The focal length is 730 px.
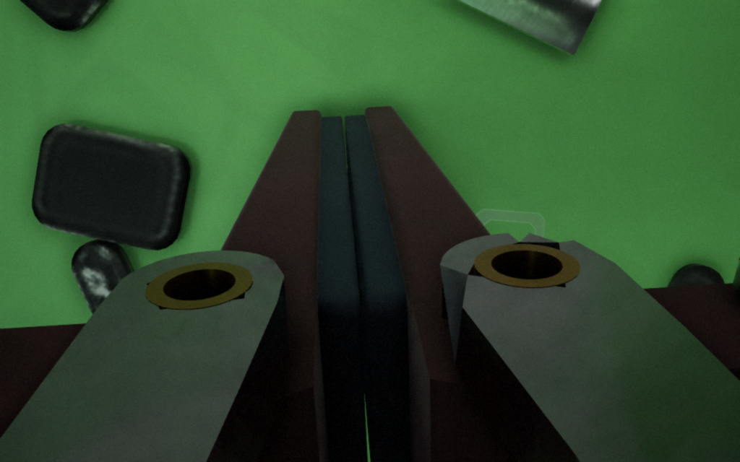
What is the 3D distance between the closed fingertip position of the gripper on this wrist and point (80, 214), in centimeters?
4.1

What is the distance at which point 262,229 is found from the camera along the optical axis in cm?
6.3

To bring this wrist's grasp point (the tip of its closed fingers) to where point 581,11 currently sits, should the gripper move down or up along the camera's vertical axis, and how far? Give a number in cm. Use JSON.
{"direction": "up", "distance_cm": 2.5}

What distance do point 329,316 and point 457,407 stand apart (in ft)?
0.048

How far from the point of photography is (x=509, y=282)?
4.0cm

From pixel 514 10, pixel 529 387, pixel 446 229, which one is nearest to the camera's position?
pixel 529 387

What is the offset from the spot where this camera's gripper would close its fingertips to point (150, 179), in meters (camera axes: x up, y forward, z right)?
(0.001, 0.003, -0.030)

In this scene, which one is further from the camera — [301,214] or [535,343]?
[301,214]

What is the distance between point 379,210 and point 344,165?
16 mm

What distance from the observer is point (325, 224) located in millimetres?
65

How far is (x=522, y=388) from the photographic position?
0.031m

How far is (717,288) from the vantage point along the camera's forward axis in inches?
1.90

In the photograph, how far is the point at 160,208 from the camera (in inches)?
4.39

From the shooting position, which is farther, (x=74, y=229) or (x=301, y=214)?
(x=74, y=229)

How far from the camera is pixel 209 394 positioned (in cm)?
3.1

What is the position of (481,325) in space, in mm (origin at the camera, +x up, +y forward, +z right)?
(-5, 36, 5)

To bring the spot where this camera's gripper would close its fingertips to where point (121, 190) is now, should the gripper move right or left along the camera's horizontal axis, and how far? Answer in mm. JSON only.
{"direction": "left", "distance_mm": 34}

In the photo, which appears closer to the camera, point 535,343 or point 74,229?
point 535,343

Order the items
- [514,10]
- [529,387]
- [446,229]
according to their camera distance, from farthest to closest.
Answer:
[514,10] → [446,229] → [529,387]

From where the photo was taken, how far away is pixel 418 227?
62mm

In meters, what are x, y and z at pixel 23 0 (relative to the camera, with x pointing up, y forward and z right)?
(0.034, 0.106, -0.051)

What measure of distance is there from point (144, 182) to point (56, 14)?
2.7 centimetres

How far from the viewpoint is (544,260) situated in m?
0.043

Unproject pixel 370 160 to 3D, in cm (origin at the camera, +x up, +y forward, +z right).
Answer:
(0.8, 8.4, 0.0)

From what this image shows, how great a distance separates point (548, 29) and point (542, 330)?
0.083m

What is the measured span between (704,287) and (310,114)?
6.6 cm
